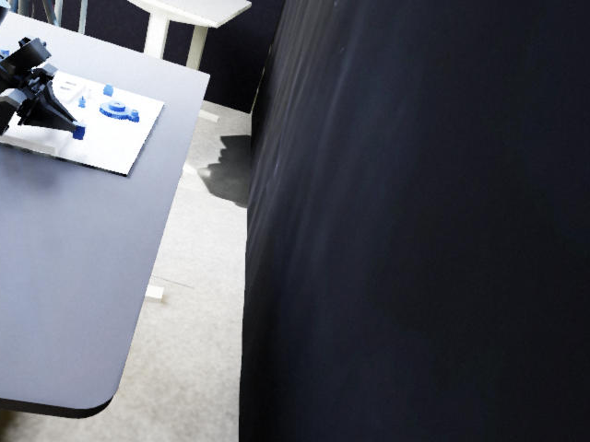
The real-world distance between the blue gear seen at (121, 109) and the surface at (116, 410) is approximately 900 mm.
Between the blue gear seen at (121, 109) and the surface at (155, 329), the one more in the foreground is the blue gear seen at (121, 109).
The depth of the surface at (80, 401) is 424 mm.
In the real scene, the surface at (63, 162) and the surface at (155, 329) are separated by 1040 mm, point to point.
